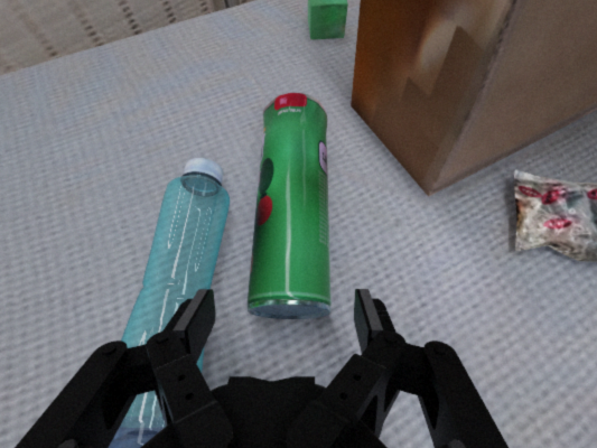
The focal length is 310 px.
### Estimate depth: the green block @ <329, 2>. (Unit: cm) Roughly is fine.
Approximately 41 cm

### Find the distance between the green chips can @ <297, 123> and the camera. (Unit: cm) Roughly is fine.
Approximately 29 cm

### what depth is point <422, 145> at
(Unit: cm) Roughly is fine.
Approximately 30 cm

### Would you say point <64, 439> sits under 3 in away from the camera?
No

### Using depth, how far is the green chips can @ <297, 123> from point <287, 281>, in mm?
Approximately 152 mm

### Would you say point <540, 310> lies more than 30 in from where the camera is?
No

